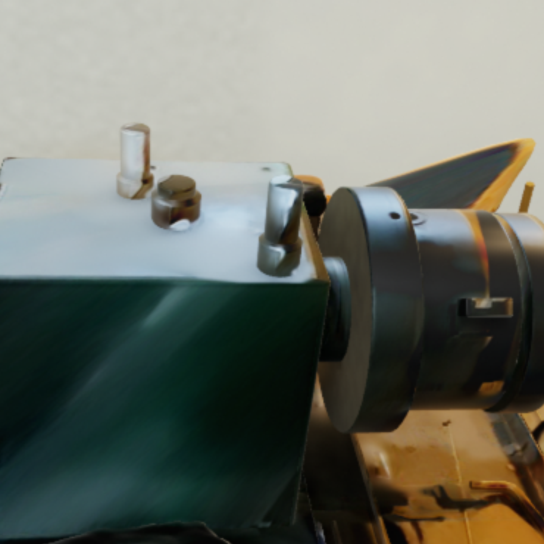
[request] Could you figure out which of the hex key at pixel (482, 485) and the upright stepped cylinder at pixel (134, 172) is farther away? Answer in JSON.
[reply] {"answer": "hex key"}
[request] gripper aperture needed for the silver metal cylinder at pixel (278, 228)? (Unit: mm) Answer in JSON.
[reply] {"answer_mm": 22}
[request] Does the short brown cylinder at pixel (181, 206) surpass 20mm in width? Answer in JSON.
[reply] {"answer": true}
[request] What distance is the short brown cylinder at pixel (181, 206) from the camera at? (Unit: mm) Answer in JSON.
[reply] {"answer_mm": 555}
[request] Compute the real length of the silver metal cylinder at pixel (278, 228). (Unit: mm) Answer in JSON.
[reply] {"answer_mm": 64}
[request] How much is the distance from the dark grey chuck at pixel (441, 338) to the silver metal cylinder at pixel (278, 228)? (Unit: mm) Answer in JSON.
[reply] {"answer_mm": 159}
